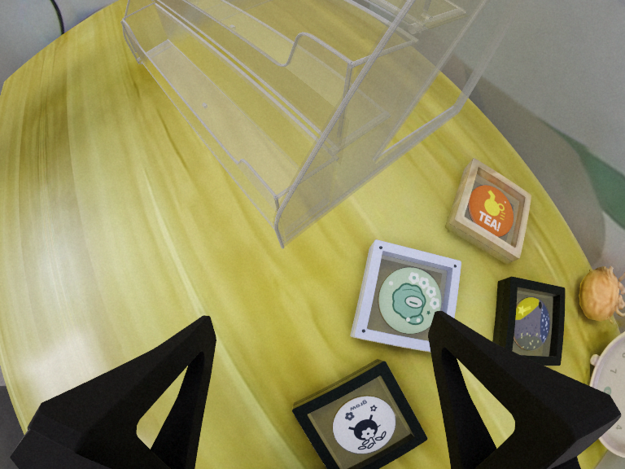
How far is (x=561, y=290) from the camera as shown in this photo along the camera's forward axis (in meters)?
0.19

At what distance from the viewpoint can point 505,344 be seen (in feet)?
0.58

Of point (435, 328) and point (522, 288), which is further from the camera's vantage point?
point (522, 288)

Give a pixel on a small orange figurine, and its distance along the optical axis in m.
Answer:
[592, 302], 0.181 m

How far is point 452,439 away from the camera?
8.0cm

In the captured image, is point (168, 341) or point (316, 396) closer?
point (168, 341)

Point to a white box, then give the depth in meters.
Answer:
(384, 300), 0.195 meters

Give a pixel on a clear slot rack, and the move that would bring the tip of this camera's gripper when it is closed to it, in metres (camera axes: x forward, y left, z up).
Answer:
[291, 98], offset (0.046, 0.015, 0.114)

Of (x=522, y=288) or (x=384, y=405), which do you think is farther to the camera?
(x=522, y=288)

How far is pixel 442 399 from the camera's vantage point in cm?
9.3

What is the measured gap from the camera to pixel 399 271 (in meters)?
0.20

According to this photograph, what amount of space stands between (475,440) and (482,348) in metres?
0.04

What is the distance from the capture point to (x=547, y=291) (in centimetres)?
19.1

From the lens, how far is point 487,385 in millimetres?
66

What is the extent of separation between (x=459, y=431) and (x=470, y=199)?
0.629ft

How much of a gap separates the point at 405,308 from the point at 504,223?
116mm

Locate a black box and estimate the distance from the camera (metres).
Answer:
(364,415), 0.170 metres

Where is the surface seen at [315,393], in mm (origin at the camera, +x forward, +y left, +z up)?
(181, -2, -106)

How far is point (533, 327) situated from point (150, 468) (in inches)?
10.16

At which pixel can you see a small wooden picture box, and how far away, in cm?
(478, 198), 22.2 cm

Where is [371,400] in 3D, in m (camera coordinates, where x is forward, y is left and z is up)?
(0.174, -0.039, -0.109)

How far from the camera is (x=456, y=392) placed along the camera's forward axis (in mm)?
88
